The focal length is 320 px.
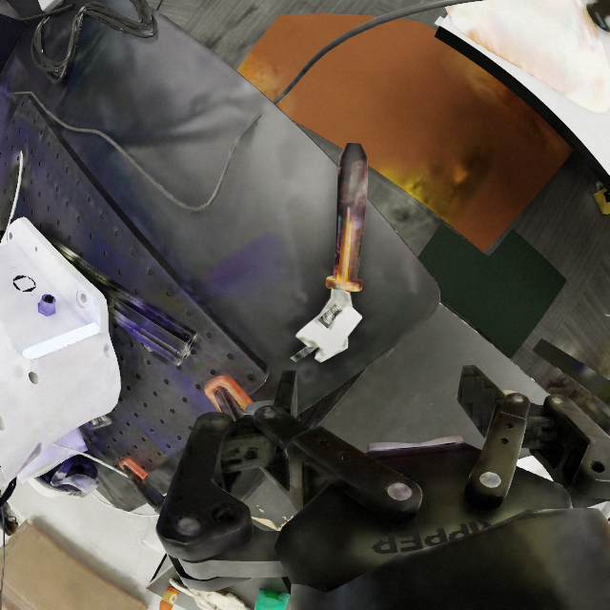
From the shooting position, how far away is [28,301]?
0.191 metres

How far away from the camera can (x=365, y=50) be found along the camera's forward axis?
0.776m

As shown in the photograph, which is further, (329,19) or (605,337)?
(605,337)

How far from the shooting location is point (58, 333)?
0.196 m

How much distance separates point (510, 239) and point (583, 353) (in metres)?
0.622

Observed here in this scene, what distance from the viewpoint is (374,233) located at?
23.2cm

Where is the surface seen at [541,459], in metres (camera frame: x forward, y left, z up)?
(0.096, -0.100, -0.065)

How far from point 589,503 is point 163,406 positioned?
0.338 meters

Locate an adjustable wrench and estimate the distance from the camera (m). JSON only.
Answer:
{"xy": [345, 264], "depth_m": 0.225}

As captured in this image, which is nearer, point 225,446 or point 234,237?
point 225,446

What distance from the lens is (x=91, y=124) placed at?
234mm

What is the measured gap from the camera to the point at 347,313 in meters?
0.241

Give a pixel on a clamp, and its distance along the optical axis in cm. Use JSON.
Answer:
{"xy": [152, 494], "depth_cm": 32.3}

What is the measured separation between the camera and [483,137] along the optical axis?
80.1 centimetres

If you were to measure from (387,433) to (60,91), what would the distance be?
0.524 metres

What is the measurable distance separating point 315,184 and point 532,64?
1.100ft

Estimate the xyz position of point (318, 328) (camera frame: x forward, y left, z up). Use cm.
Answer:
(24.8, -1.1, -1.8)

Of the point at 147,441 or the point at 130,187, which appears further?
the point at 147,441

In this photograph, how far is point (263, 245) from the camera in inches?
9.72
